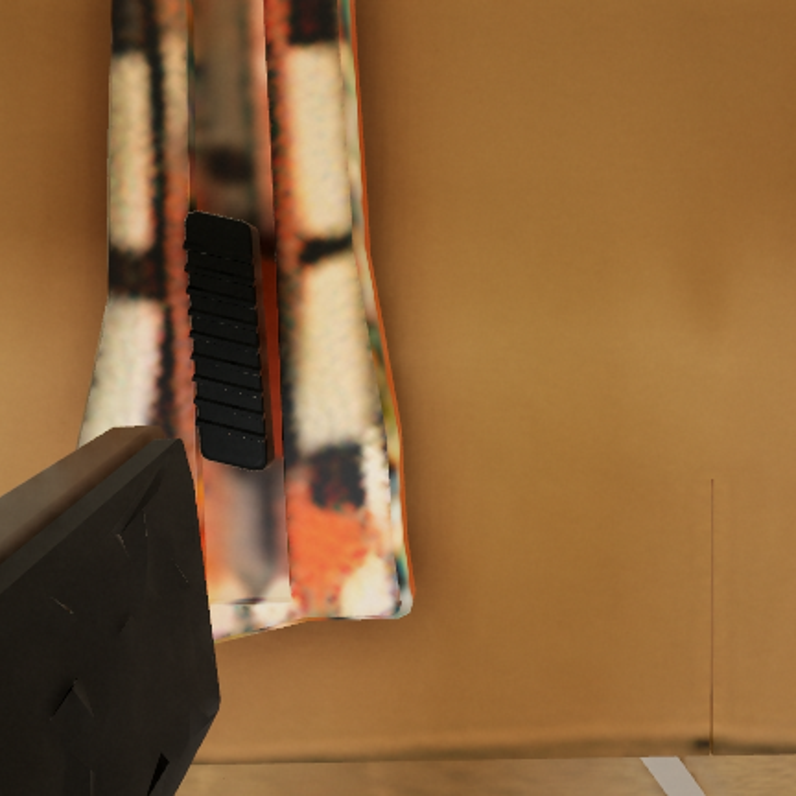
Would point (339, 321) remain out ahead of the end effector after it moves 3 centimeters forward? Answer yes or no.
Yes.

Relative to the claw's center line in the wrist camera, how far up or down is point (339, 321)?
Point (339, 321) is 0.8 centimeters up.

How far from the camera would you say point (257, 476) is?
Around 14.0 centimeters.

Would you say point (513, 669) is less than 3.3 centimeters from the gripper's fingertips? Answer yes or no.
No.

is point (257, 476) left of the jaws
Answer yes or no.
Yes.

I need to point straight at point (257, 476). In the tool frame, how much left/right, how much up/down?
Go 4.0 centimeters left and 1.5 centimeters down.

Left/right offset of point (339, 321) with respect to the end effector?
Best guess: 2.7 centimeters left.

